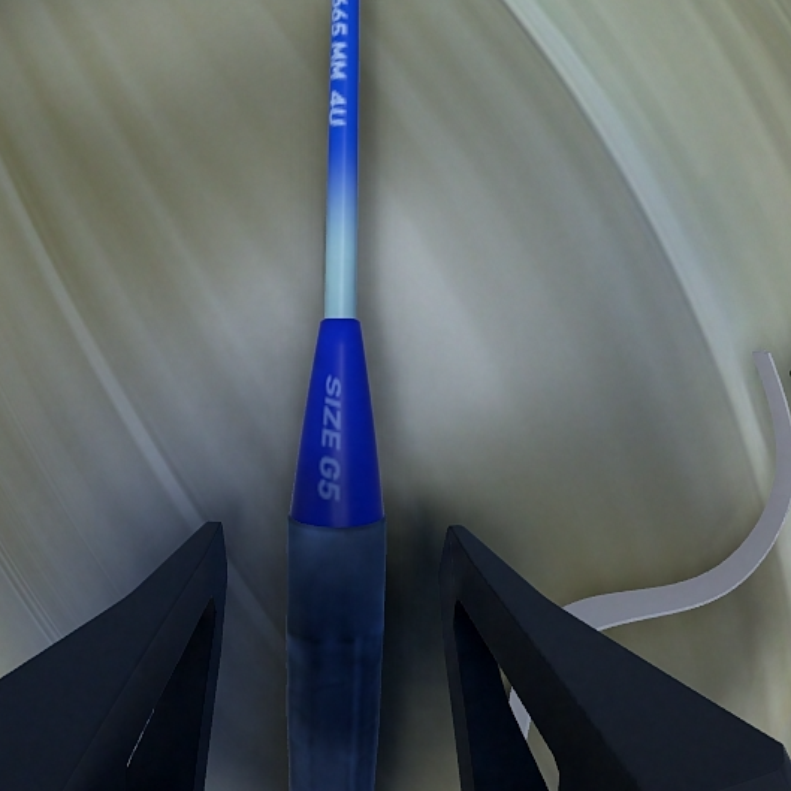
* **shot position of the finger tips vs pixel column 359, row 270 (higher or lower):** Lower
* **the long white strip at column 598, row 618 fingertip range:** 7.7 centimeters
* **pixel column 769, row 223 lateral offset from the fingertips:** Right 13.3 centimeters
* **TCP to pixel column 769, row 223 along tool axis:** 6.3 centimeters
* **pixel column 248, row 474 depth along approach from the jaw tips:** 3.2 centimeters
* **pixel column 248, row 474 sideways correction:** Left 2.1 centimeters
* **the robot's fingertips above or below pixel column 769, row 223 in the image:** Below
